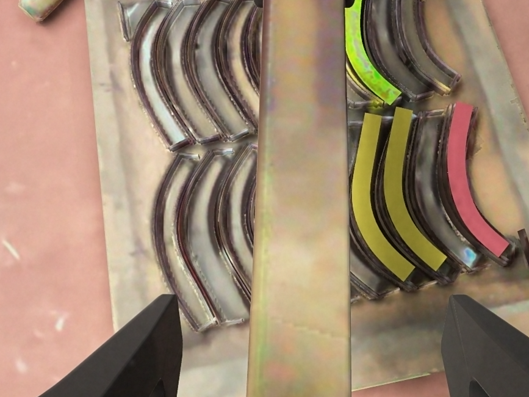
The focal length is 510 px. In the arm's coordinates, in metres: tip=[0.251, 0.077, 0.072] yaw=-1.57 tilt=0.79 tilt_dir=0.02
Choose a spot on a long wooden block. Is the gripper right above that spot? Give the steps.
Long wooden block: at (295, 348)
Spot straight below the gripper: (308, 322)
Gap right in the image: about -0.004 m
Gap up in the image: about -0.006 m
Image right, in the arm's axes = (cos(yaw), sin(yaw)) = (cos(-1.57), sin(-1.57)) = (0.001, -1.000)
Image up, in the arm's axes = (-sin(yaw), cos(yaw)) = (1.000, 0.001)
Move = gap right * image right + gap up * image up = -0.004 * (0.001, -1.000) + (-0.006) * (1.000, 0.001) = (-0.006, 0.004) m
New position = tip + move = (0.251, 0.077) + (-0.006, 0.004) = (0.245, 0.081) m
Length of the move = sqrt((-0.006)^2 + 0.004^2) = 0.007 m
Lined up (within 0.02 m)? 0.007 < 0.02, so yes
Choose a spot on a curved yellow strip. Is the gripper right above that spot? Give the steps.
Curved yellow strip: at (399, 206)
Spot straight below the gripper: (308, 322)
Gap right in the image: about 0.048 m
Gap up in the image: about 0.056 m
Image right, in the arm's axes = (cos(yaw), sin(yaw)) = (cos(-1.57), sin(-1.57)) = (0.001, -1.000)
Image up, in the arm's axes = (-sin(yaw), cos(yaw)) = (1.000, 0.001)
Move = gap right * image right + gap up * image up = 0.048 * (0.001, -1.000) + 0.056 * (1.000, 0.001) = (0.056, -0.048) m
New position = tip + move = (0.251, 0.077) + (0.056, -0.048) = (0.307, 0.029) m
Length of the move = sqrt(0.056^2 + (-0.048)^2) = 0.074 m
Lined up (within 0.02 m)? 0.074 >= 0.02, so no
